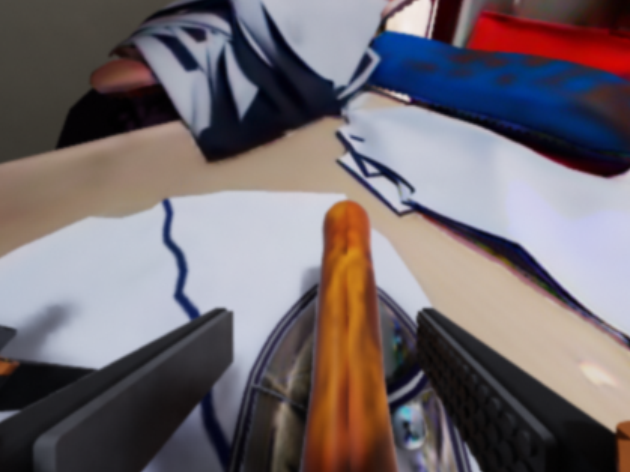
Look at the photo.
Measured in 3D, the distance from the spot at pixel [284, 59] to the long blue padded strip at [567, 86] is 448 mm.
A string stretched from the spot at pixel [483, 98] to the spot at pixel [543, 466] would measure 524 mm.
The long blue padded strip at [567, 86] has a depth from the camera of 337 mm.
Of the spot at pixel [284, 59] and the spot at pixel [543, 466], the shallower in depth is the spot at pixel [543, 466].
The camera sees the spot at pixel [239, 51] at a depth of 475 mm.
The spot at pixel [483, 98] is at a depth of 409 mm.
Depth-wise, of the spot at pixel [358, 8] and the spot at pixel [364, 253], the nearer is the spot at pixel [364, 253].
